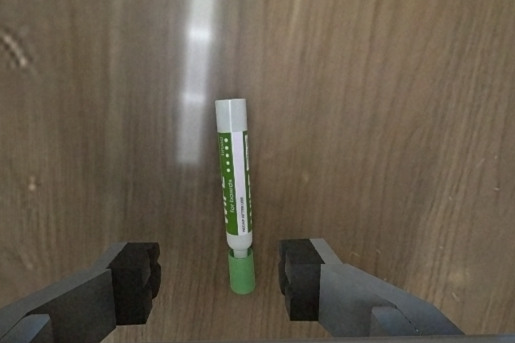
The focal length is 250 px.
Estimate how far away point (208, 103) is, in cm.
15.5
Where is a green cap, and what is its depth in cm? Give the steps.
Position in the image: (239, 286)
Edges: (230, 271), (253, 270)
Span in the image = sqrt((253 - 230)^2 + (271 - 270)^2) = 23 px
True span: about 1.5 cm
Depth = focal length * true span / span in the image = 250 * 1.5 / 23 = 16.3 cm
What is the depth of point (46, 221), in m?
0.166
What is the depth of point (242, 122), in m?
0.141
